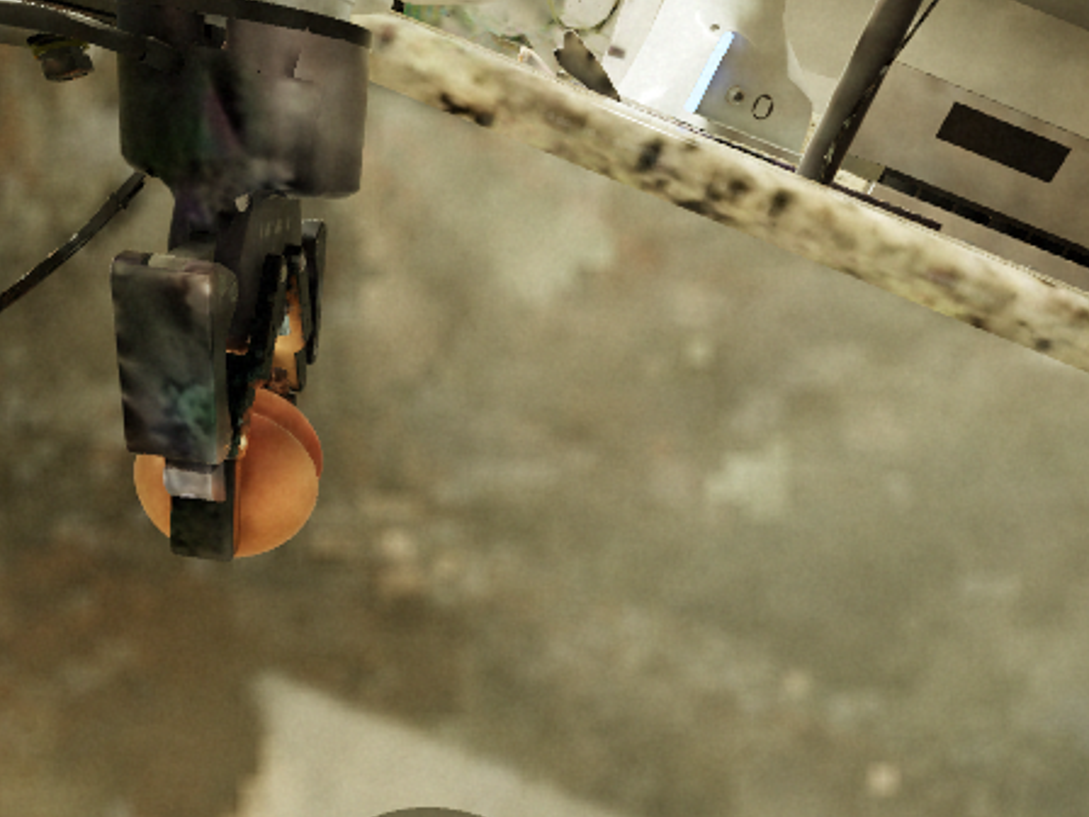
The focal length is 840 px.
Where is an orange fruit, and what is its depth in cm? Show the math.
Location: (273, 494)
Edge pixels: (266, 551), (293, 406)
Size in pixels = sqrt((293 - 266)^2 + (551 - 406)^2) = 147 px
True size: about 5.5 cm
Distance from the camera = focal length * true size / size in pixels = 840 * 5.5 / 147 = 31.4 cm
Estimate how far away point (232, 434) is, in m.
0.26
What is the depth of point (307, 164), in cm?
25.1
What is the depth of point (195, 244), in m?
0.25
